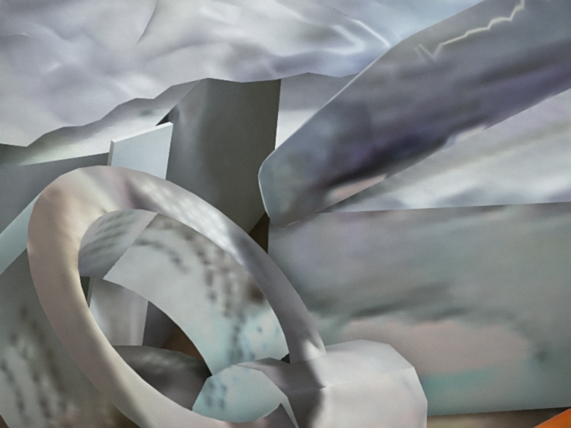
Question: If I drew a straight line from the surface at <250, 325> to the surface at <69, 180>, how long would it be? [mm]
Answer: 63 mm

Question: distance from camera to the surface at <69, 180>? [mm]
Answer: 410 mm

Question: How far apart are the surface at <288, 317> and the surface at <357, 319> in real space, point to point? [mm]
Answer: 38 mm

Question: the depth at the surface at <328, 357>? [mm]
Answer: 431 mm

